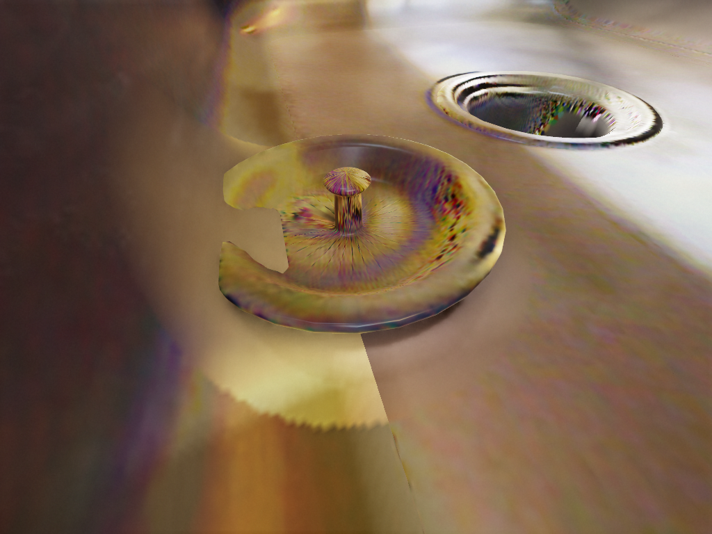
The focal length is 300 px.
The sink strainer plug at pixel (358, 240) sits 84 millimeters from the camera.
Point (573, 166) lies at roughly 119 millimeters from the camera.
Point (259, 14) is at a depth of 280 millimeters.
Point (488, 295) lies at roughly 75 millimeters from the camera.
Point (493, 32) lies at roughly 280 millimeters from the camera.
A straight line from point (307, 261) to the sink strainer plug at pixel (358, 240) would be 15 millimeters long.
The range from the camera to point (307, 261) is 79 millimeters.
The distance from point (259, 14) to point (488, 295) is 337 millimeters.
